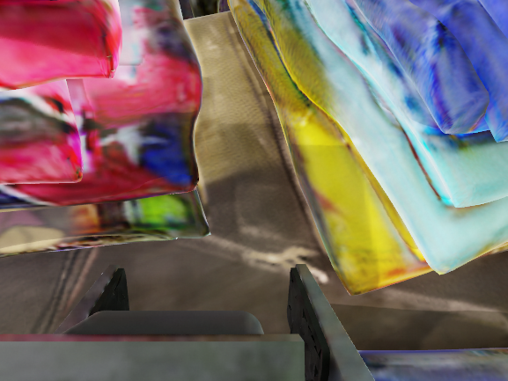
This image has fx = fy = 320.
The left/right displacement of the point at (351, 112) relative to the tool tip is six centimetres to the right.
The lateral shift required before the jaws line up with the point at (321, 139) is five centimetres to the right.
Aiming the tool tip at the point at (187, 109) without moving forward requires one centimetre to the left and seven centimetres up.
